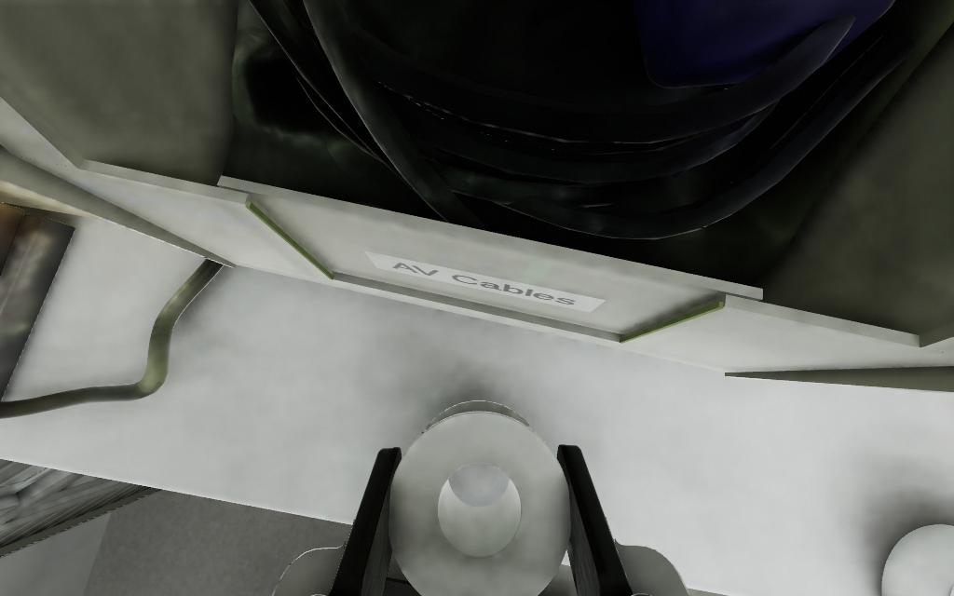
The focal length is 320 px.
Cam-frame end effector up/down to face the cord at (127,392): Up.
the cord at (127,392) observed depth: 0.118 meters.
